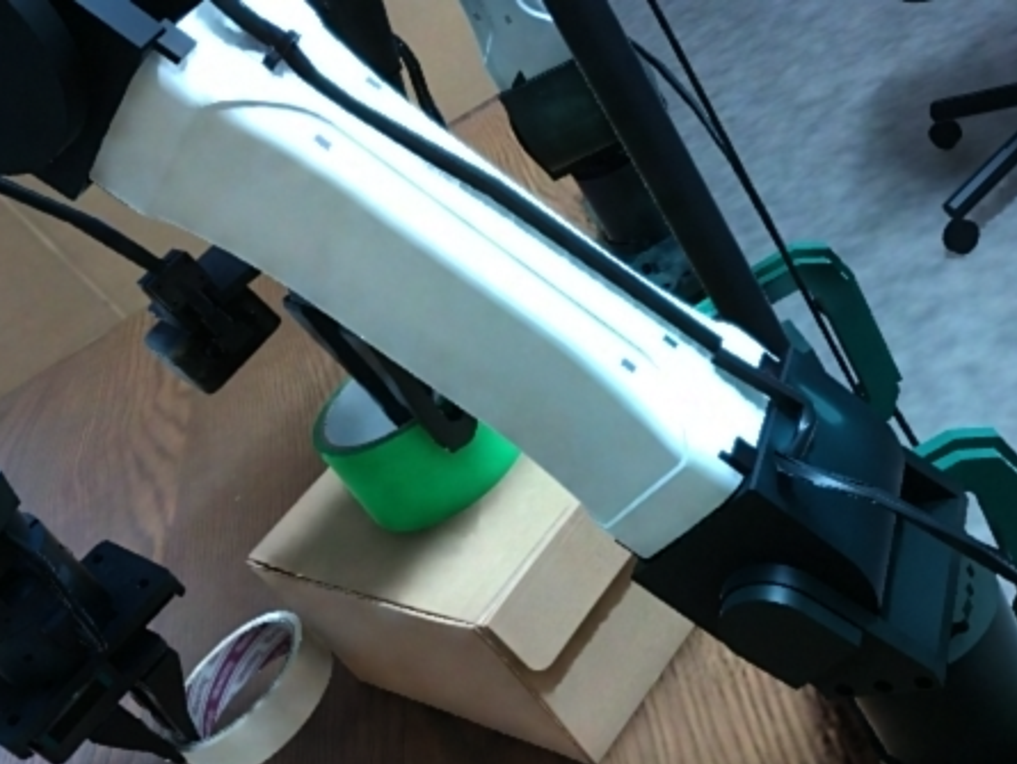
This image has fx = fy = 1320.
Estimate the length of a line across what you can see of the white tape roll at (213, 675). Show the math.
Actual span ≈ 8.6 cm
Edge pixels: (186, 759), (312, 632)
Span in pixels = √((312 − 186)² + (759 − 632)²) = 179 px
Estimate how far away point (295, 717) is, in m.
0.663
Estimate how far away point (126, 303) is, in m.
1.407
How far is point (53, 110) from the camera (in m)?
0.324
